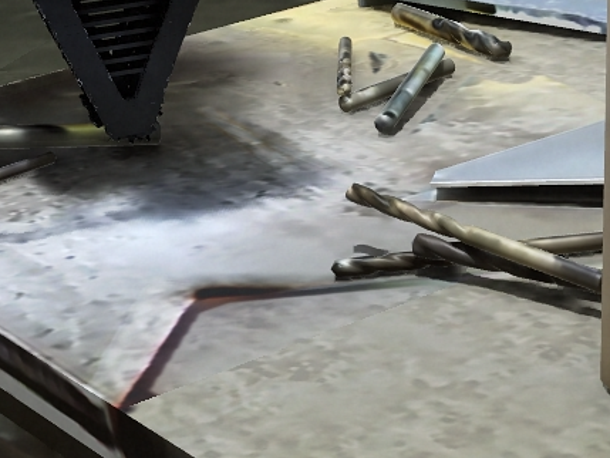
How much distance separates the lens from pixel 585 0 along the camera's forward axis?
83.1 cm

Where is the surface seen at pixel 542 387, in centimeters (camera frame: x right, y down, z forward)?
(6.2, 4.1, 52.9)

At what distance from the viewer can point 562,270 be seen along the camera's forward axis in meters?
0.568

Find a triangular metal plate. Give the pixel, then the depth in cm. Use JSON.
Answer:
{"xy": [539, 161], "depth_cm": 66.3}

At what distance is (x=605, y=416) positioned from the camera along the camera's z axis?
511 millimetres

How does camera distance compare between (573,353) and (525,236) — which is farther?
(525,236)

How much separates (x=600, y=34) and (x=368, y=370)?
314mm

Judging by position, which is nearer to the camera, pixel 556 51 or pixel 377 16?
pixel 556 51

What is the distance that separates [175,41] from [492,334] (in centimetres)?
19.0

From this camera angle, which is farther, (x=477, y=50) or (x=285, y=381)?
(x=477, y=50)

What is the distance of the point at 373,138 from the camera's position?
0.721 meters

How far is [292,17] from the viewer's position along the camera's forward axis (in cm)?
87.5

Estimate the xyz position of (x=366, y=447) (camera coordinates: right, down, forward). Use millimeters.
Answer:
(15, 54, 505)

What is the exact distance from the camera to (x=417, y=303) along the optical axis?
58.5 cm

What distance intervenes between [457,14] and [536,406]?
0.368 m

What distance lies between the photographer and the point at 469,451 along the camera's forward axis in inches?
19.65

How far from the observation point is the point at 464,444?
1.650 ft
